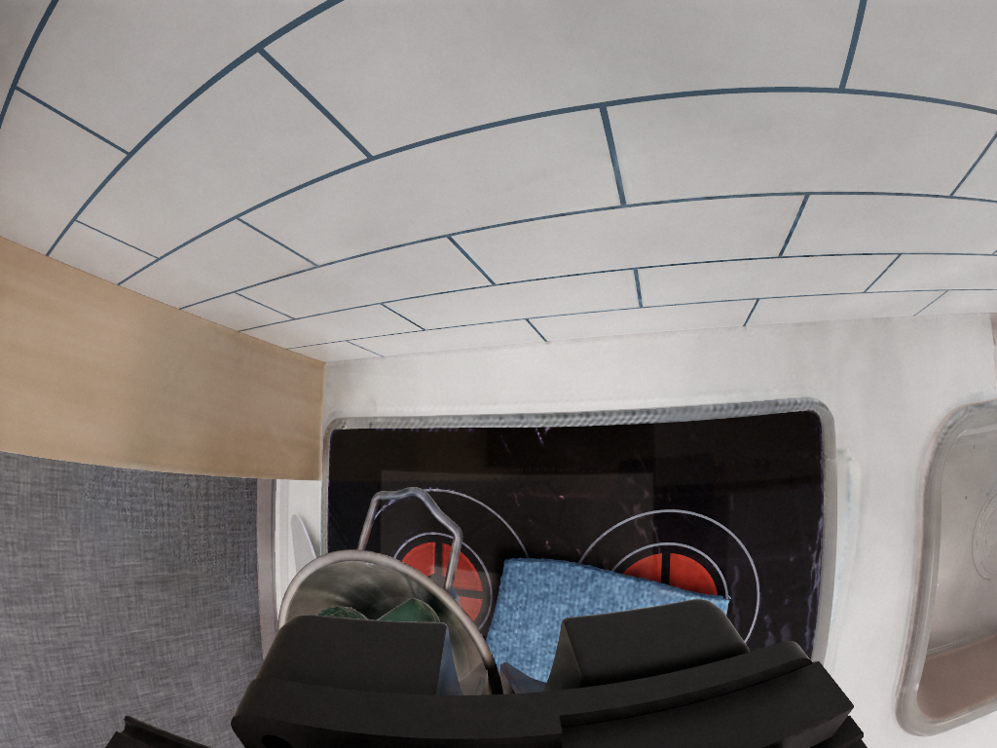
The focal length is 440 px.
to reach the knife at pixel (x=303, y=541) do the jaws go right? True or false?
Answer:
False
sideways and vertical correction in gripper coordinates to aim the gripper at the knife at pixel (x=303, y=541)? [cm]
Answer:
11.5 centimetres to the left / 2.5 centimetres down
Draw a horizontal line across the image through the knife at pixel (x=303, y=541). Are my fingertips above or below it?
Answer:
Below
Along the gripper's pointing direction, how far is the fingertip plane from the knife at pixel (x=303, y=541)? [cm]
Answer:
11.7 centimetres
